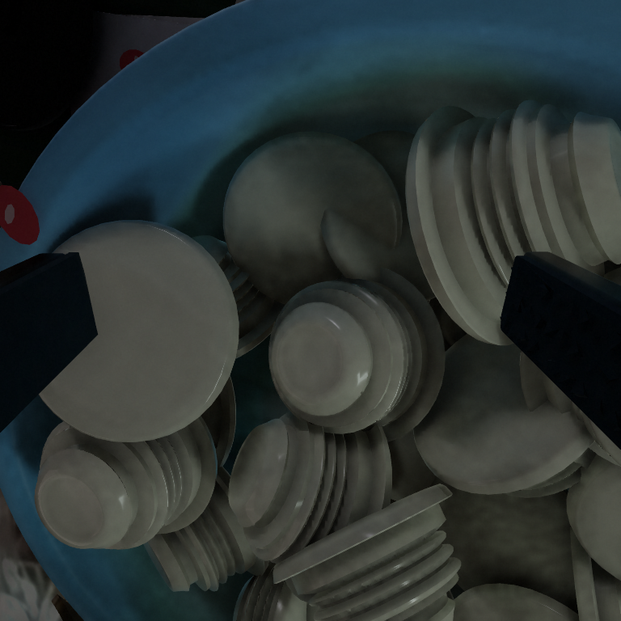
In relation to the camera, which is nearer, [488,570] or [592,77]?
[592,77]

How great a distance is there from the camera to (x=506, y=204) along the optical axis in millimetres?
111

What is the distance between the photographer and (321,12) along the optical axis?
10.8cm

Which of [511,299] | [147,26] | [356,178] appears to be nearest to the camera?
[511,299]

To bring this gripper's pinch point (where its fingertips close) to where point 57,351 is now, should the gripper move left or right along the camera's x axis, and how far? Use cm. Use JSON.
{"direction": "left", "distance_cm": 4.7}

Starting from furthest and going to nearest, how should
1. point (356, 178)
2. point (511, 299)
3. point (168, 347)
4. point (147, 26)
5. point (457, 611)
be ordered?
point (147, 26), point (457, 611), point (356, 178), point (168, 347), point (511, 299)

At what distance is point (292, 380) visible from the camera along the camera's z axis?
0.165 metres

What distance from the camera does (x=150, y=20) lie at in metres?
0.235

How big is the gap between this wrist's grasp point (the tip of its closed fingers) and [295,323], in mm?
72

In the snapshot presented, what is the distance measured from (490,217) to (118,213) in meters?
0.148

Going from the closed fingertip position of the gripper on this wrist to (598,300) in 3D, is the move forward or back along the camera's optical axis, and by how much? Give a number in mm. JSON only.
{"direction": "back", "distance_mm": 27}

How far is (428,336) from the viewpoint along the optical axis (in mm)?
176

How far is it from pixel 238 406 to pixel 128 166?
8.19 inches

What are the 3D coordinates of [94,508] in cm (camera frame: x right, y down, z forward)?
(-8.6, 7.9, 16.2)

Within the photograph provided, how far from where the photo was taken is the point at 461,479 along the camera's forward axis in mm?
151

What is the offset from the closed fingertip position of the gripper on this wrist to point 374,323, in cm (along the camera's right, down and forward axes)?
(2.8, 0.9, 6.7)

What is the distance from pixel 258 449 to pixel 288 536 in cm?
3.7

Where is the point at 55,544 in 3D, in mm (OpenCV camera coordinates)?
(-131, 120, 209)

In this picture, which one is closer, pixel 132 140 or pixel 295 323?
pixel 132 140

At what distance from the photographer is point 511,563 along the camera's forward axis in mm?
197

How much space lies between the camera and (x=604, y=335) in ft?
0.207

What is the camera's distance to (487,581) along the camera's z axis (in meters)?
0.207

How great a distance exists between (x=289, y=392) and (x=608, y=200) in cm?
12.1

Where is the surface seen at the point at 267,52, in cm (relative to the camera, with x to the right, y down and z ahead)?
(-1.2, -7.3, 11.5)

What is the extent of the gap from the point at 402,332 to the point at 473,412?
4.4 cm

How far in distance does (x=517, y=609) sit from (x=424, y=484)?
0.063m

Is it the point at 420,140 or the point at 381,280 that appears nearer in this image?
the point at 420,140
